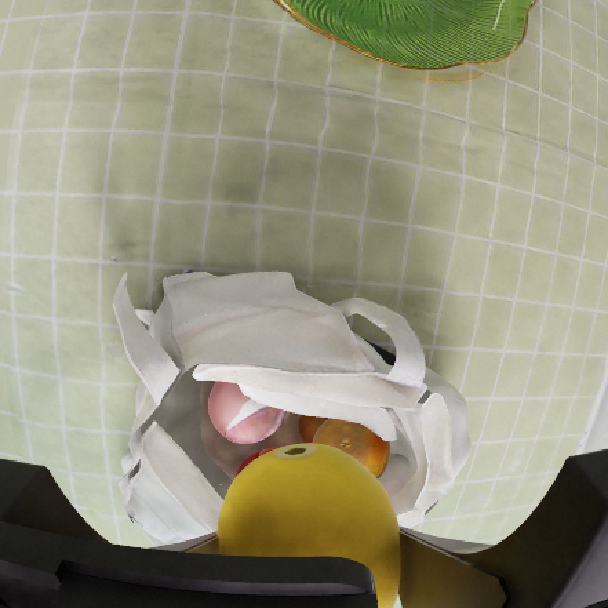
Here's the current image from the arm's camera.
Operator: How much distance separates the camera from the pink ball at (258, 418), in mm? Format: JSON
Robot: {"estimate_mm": 236}
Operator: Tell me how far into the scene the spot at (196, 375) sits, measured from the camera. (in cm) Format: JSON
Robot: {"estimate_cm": 19.5}
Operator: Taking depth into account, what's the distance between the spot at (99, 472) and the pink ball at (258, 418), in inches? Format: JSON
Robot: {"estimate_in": 7.5}
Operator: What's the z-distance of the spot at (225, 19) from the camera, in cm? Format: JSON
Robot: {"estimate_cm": 25.4}
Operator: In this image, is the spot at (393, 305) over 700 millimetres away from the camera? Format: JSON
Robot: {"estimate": false}
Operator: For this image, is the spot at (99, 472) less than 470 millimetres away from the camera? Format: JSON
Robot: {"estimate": true}
